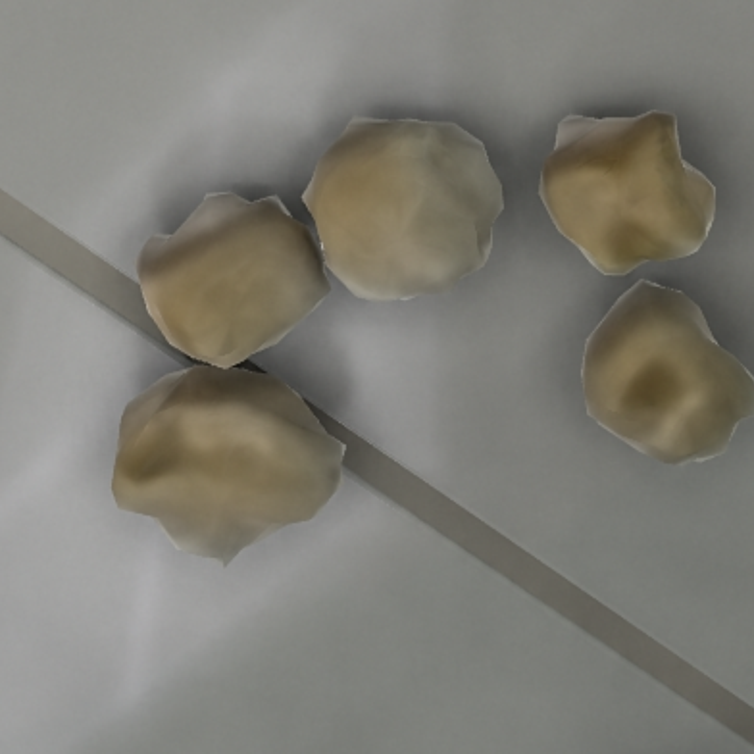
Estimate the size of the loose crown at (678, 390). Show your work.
Physical size ≈ 1.3 cm
Edges: (600, 323), (731, 436)
Size in the image = √((731 − 600)² + (436 − 323)²) = 173 px
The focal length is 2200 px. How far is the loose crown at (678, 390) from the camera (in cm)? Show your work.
Depth = focal length × physical size / size in the image = 2200 × 1.3 / 173 = 16.5 cm
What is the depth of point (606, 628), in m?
0.189
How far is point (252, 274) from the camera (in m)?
0.154
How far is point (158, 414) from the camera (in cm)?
16.3
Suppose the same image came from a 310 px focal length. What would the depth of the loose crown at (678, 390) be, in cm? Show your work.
Depth = focal length × physical size / size in the image = 310 × 1.3 / 173 = 2.3 cm
